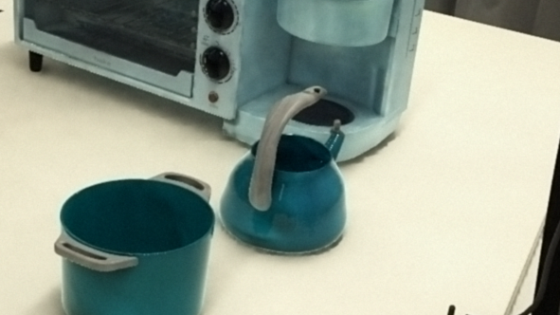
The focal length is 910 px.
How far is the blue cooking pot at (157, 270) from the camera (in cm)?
65.7
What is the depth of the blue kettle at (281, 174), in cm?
80.3
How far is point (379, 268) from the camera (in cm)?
81.2
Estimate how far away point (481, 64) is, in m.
1.37
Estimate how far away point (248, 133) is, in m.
0.99
